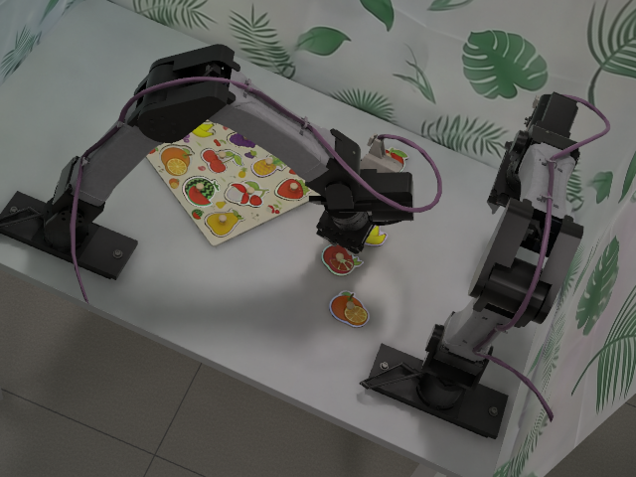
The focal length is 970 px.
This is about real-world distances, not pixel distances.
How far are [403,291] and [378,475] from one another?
0.752 metres

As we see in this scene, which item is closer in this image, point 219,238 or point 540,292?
point 540,292

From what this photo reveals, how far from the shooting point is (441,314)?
156.1 centimetres

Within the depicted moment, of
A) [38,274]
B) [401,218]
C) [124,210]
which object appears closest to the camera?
[401,218]

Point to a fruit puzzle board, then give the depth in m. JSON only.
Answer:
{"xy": [173, 164], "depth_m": 1.631}

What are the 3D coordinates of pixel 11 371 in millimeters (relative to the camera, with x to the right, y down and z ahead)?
(-684, 296, 2161)

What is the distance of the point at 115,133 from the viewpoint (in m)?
1.280

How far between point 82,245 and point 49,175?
0.538 ft

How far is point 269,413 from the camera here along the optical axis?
2.214 metres

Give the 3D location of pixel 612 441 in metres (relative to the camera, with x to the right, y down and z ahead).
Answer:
(0.710, 0.490, 2.334)

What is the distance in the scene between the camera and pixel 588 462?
7.516 ft

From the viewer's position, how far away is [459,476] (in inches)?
55.65

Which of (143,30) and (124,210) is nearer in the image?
(124,210)

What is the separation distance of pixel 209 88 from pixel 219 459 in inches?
46.28

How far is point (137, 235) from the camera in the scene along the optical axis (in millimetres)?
1542

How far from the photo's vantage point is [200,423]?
2171 millimetres

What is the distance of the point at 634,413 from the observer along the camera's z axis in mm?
2389

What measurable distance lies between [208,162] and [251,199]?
0.338 ft
